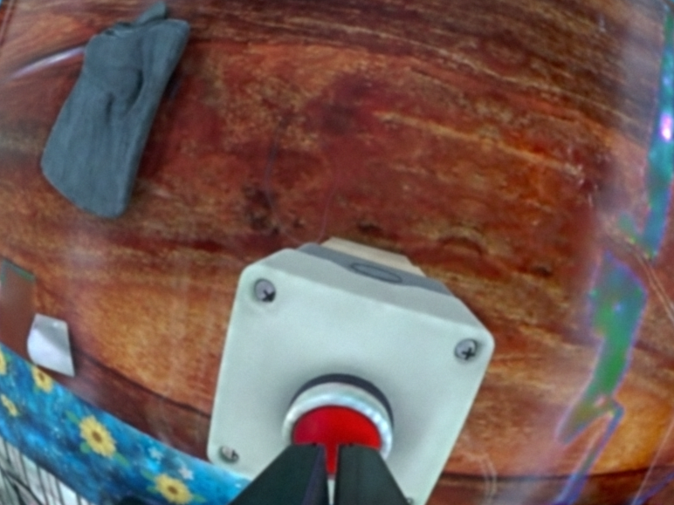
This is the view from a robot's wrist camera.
TCP line-up move for the dark grey pouch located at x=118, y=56 (cm; count left and down as positive) = 22.8, -19.3
finger-to-point x=615, y=464 gap (cm) = 42.8
point x=179, y=499 left or right of hand = left
up/down move to align with point x=354, y=64 (tool frame) (cm; positive means down) = -17.2
the dark grey pouch approach depth from the jaw tips (cm) = 20.6
